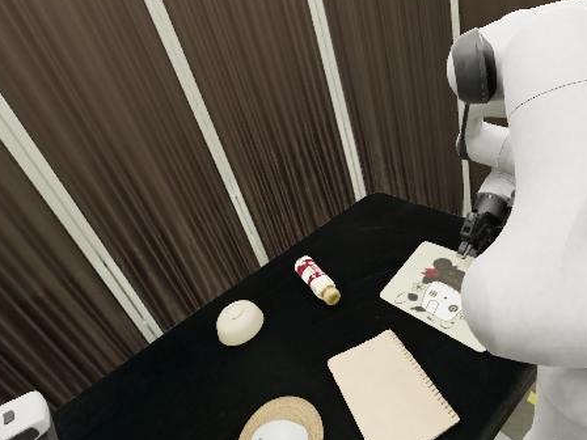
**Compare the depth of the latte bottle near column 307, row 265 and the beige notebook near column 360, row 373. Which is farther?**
The farther one is the latte bottle.

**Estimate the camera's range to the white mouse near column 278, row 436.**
Looks like 61 centimetres.

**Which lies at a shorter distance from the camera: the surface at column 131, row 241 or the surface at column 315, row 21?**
The surface at column 315, row 21 is in front.

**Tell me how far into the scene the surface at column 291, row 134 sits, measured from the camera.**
139 centimetres or so.

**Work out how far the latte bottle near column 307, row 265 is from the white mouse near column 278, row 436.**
About 42 centimetres apart.

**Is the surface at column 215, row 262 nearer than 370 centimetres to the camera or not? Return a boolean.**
true

